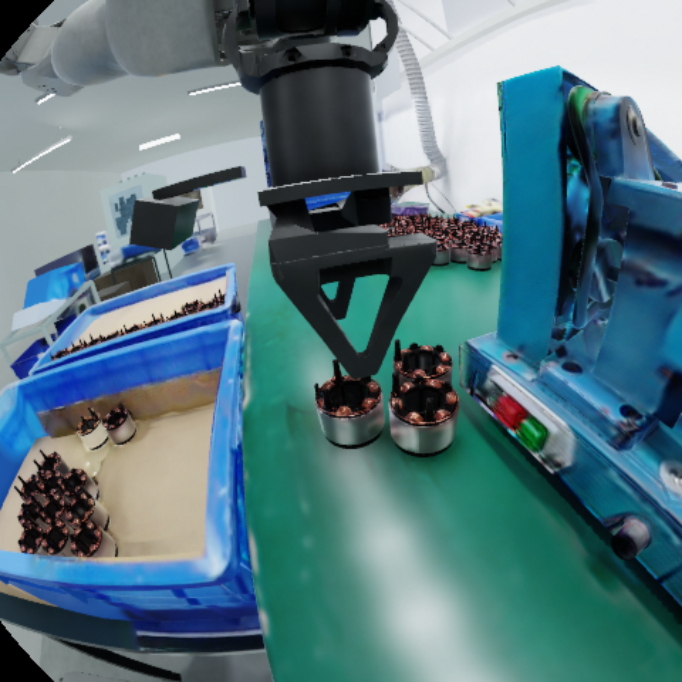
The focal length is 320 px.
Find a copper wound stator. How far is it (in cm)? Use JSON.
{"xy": [422, 418], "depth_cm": 20.4}
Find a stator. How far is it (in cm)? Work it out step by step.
Pixel: (363, 422)
Endpoints: (316, 406), (383, 401)
Apparent size = sqrt((383 - 316)**2 + (406 - 401)**2) = 67 px
True size ~ 4.7 cm
Distance from the camera = focal length * true size / apparent size = 320 * 4.7 / 67 = 22.4 cm
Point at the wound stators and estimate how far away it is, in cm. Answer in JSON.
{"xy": [60, 490], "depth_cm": 23.3}
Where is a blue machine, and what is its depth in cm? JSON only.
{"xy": [573, 370], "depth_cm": 16.2}
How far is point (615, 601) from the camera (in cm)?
9.6
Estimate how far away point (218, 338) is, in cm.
41.6
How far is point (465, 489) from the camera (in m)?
0.19
